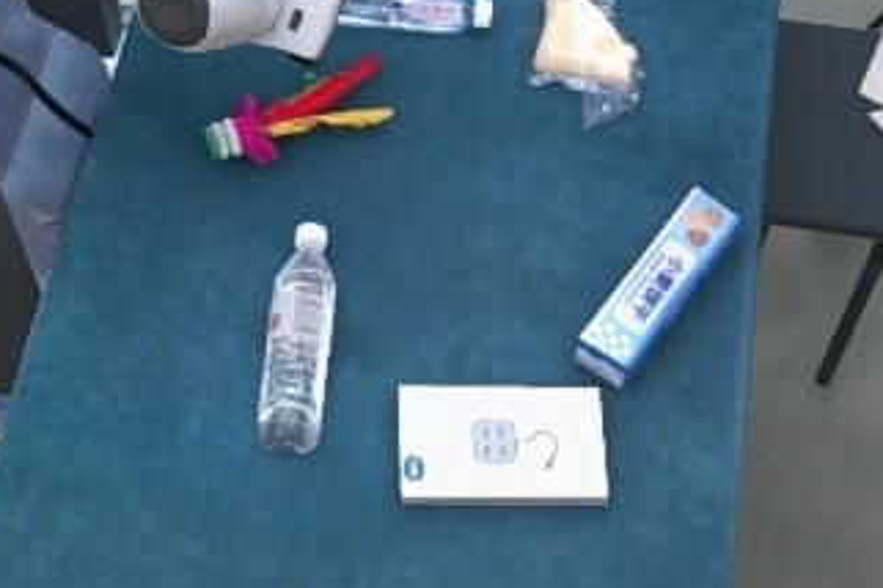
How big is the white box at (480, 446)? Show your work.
Physical size ≈ 19.2 cm
Edge pixels: (399, 446), (602, 446)
Size in the image = 602 - 399 = 203 px
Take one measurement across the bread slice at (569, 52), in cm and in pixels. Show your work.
Physical size ≈ 12.1 cm
Edge pixels: (528, 47), (640, 61)
Size in the image = sqrt((640 - 528)^2 + (61 - 47)^2) = 113 px
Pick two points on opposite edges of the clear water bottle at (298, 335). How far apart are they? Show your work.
Physical size ≈ 22.0 cm
Edge pixels: (285, 452), (309, 239)
Size in the image = sqrt((309 - 285)^2 + (452 - 239)^2) = 214 px
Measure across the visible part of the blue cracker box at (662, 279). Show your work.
Physical size ≈ 21.8 cm
Edge pixels: (594, 371), (720, 203)
Size in the image = sqrt((720 - 594)^2 + (371 - 203)^2) = 210 px
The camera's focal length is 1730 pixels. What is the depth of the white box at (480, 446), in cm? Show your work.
Distance = focal length * physical size / size in the image = 1730 * 19.2 / 203 = 163.6 cm
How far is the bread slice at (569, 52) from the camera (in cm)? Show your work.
Distance = focal length * physical size / size in the image = 1730 * 12.1 / 113 = 185.2 cm
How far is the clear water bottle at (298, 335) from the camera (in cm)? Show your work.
Distance = focal length * physical size / size in the image = 1730 * 22.0 / 214 = 177.9 cm
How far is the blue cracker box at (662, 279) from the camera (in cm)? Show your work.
Distance = focal length * physical size / size in the image = 1730 * 21.8 / 210 = 179.6 cm
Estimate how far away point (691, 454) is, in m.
1.66
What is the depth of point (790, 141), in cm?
214.7
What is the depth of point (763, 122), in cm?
184.7
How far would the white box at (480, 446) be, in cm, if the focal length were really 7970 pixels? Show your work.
Distance = focal length * physical size / size in the image = 7970 * 19.2 / 203 = 753.8 cm
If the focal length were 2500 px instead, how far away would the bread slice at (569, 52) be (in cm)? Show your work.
Distance = focal length * physical size / size in the image = 2500 * 12.1 / 113 = 267.7 cm
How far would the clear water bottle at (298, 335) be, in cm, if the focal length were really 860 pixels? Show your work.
Distance = focal length * physical size / size in the image = 860 * 22.0 / 214 = 88.4 cm
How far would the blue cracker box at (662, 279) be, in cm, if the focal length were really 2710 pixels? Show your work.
Distance = focal length * physical size / size in the image = 2710 * 21.8 / 210 = 281.3 cm
